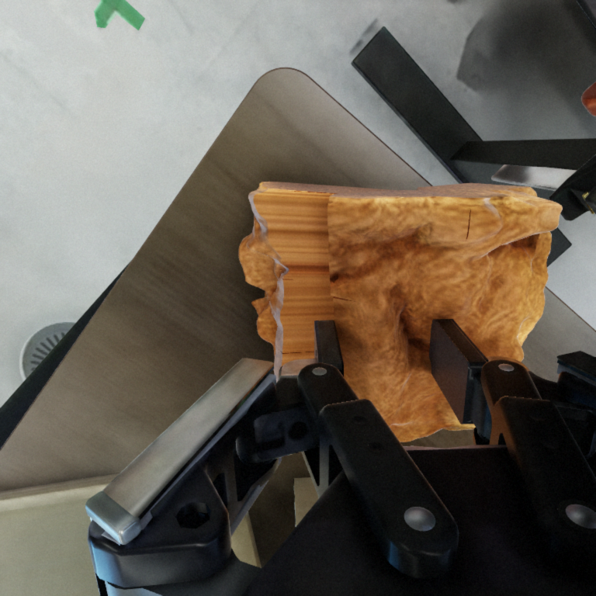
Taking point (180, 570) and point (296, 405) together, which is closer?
point (180, 570)

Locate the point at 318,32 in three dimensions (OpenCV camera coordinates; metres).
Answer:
(0.038, -0.485, 0.816)

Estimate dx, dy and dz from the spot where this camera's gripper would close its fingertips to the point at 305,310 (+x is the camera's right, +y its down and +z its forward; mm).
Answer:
(-29, -11, 15)

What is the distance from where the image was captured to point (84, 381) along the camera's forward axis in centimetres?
23.2

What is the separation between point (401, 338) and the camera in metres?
0.165

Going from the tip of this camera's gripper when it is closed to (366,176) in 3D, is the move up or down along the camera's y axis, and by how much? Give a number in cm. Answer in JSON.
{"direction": "up", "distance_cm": 7.2}

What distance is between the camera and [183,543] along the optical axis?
0.237 feet

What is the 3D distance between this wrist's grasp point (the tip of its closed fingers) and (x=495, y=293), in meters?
0.046

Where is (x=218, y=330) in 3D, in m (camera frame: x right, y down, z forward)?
(-0.040, 0.016, 0.227)

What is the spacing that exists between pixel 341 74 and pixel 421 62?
0.152 m

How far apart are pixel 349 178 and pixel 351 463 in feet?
0.491

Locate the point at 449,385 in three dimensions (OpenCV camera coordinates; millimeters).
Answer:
(51, 29, 149)

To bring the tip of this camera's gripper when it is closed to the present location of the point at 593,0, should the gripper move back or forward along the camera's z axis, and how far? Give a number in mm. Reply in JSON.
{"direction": "forward", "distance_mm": 19}

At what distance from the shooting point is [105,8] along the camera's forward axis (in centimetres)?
78.6

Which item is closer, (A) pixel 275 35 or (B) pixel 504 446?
(B) pixel 504 446

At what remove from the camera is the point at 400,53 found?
810 mm

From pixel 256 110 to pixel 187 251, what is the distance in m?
0.071

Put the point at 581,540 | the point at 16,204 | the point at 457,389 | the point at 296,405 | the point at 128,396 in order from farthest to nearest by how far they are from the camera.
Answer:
the point at 16,204
the point at 128,396
the point at 457,389
the point at 296,405
the point at 581,540

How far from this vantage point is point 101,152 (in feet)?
2.817

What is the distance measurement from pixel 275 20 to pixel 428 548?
917 millimetres

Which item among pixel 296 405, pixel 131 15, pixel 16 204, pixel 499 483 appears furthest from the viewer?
pixel 16 204

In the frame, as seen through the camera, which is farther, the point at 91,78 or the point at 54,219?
the point at 54,219

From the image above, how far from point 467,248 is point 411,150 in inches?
31.87

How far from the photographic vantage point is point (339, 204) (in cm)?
13.9

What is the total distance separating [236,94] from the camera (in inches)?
33.09

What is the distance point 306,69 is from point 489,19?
1.145 ft

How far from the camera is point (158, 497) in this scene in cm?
7.7
